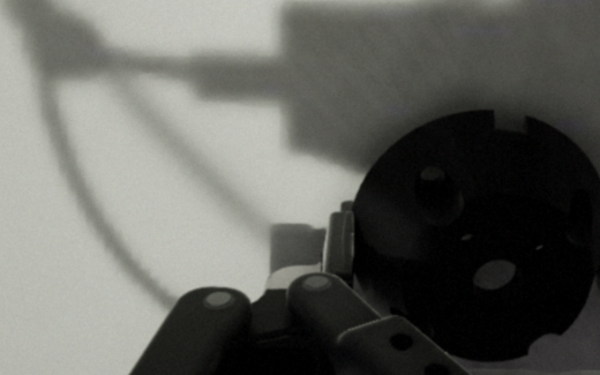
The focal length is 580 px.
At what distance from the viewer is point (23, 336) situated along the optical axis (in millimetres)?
206

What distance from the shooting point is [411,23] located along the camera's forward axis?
0.157 metres

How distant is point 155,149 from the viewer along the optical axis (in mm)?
178

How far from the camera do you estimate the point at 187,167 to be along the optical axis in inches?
7.05

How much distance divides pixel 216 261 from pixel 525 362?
0.109 m

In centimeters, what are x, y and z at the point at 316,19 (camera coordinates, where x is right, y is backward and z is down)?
(0.5, -15.9, -4.6)

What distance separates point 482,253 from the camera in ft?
0.440

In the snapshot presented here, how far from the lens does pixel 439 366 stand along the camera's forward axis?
0.086 m

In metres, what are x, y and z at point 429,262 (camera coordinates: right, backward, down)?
(0.031, -0.136, 0.018)

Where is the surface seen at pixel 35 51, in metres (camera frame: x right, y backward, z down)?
(-0.071, -0.171, -0.037)

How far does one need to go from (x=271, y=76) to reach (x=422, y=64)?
0.140ft

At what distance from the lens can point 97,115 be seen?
6.93 inches

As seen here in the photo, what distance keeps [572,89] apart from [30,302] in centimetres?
17.9

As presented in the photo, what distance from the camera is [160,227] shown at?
18.7 centimetres

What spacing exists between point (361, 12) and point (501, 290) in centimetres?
8.3

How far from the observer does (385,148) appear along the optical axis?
0.170m
